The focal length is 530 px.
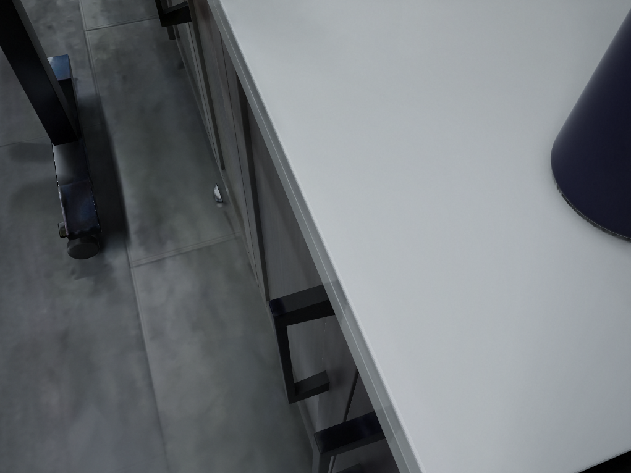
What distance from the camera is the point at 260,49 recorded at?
344 mm

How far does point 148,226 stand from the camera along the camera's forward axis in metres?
1.286

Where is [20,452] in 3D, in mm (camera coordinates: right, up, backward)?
(-558, -410, -1000)

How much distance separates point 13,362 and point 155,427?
0.339m

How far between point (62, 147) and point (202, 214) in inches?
14.04

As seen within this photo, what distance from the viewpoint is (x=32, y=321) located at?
3.758 ft

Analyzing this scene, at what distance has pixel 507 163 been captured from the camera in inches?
11.61

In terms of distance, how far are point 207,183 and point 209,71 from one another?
1.632 ft

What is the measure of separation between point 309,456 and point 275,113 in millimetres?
851

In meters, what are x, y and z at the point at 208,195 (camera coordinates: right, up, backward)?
(-0.271, 0.104, -1.341)

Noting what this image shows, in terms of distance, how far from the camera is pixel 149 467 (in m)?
0.991

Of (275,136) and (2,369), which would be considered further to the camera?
(2,369)

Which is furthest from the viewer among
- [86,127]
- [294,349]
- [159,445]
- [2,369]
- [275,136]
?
[86,127]

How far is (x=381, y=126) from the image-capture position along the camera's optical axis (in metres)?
0.309

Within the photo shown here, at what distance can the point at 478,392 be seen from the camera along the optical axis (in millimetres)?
225

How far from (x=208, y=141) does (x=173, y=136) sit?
9.9 cm

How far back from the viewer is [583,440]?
0.705 feet

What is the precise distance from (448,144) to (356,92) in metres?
0.066

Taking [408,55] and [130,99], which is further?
[130,99]

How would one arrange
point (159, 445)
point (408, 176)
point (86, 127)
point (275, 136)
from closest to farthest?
point (408, 176) < point (275, 136) < point (159, 445) < point (86, 127)

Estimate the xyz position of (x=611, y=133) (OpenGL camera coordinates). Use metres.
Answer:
(0.132, 0.046, -0.235)

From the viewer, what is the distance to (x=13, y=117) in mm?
1475

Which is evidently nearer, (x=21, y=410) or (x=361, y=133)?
(x=361, y=133)
